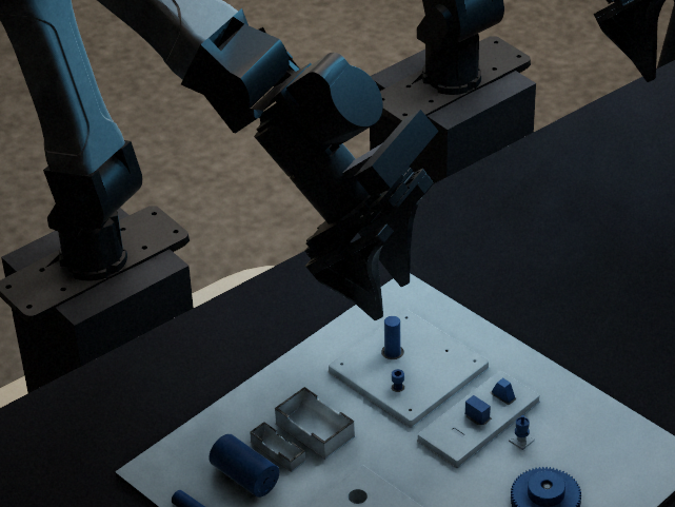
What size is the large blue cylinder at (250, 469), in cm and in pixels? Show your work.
Real span ≈ 6.6 cm
Opposite edges: (214, 443), (274, 486)
Span in pixels = √((274 − 214)² + (486 − 443)²) = 74 px
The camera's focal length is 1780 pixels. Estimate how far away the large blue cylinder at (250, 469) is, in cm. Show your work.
Distance = focal length × real span ÷ span in pixels = 1780 × 6.6 ÷ 74 = 158.8 cm
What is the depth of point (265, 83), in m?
1.566
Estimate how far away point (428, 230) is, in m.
1.888
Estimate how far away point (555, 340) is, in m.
1.756
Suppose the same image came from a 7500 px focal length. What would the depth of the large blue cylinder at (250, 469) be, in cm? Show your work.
Distance = focal length × real span ÷ span in pixels = 7500 × 6.6 ÷ 74 = 668.9 cm
